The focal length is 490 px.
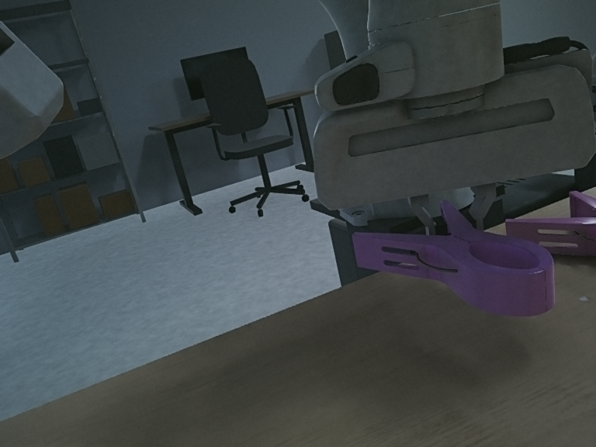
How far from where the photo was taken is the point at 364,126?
1.132 feet

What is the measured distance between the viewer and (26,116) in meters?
0.22

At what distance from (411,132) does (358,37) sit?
223mm

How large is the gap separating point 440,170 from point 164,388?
25.6 centimetres

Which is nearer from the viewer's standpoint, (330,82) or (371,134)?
(330,82)

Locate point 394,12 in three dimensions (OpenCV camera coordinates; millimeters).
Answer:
(61, -133, 307)

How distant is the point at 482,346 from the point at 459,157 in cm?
13.2

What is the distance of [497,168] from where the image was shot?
0.35 m

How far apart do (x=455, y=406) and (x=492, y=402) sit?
0.02 meters

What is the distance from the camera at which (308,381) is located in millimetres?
324

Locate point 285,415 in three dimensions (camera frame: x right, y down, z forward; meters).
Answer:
(-0.007, 0.117, 0.297)

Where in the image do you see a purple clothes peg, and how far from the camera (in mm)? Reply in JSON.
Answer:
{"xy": [524, 282], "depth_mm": 278}

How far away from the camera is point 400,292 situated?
0.41 metres

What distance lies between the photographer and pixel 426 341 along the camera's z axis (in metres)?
0.34

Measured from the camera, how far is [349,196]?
367 millimetres

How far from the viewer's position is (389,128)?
35.0cm

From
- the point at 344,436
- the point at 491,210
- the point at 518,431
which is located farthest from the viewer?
the point at 491,210

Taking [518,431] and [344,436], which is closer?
[518,431]
